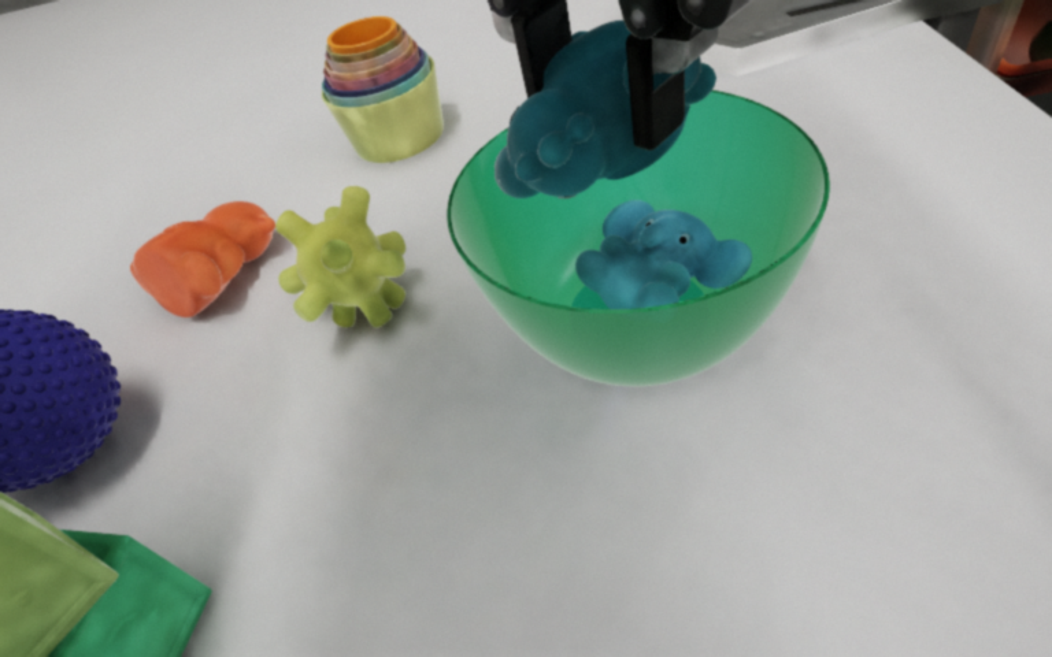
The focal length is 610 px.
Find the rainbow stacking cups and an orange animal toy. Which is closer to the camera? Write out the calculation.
Rainbow stacking cups: at (400, 130), depth ≈ 44.0 cm
Orange animal toy: at (170, 260), depth ≈ 34.9 cm
Depths: 34.9 < 44.0
Closer: orange animal toy
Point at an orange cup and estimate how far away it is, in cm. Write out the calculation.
Location: (355, 30)
Opposite edges: (328, 46), (395, 24)
Apparent size = sqrt((395 - 328)^2 + (46 - 24)^2) = 71 px
Actual size ≈ 4.8 cm
Depth = focal length * actual size / apparent size = 610 * 4.8 / 71 = 41.2 cm
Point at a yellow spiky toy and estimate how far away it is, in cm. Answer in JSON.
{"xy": [344, 270], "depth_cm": 30.4}
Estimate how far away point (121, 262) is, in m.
0.44
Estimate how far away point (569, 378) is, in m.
0.29
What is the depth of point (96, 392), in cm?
28.7
